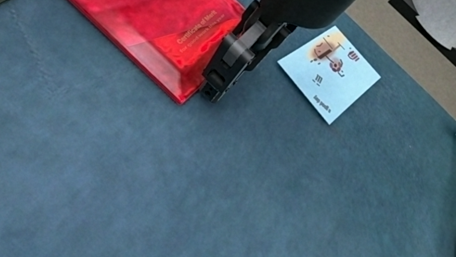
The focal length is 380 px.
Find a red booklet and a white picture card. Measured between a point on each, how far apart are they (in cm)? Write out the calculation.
Red booklet: pixel (142, 6), depth ≈ 37.0 cm
White picture card: pixel (318, 62), depth ≈ 46.5 cm
Difference in the image plane ≈ 20.4 cm
Depth difference = 46.5 − 37.0 = 9.5 cm
Total distance = √(difference in the image plane² + depth difference²) = √(20.4² + 9.5²) = 22.5 cm
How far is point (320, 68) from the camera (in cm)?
46.2
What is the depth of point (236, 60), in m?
0.277
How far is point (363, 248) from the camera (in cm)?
38.3
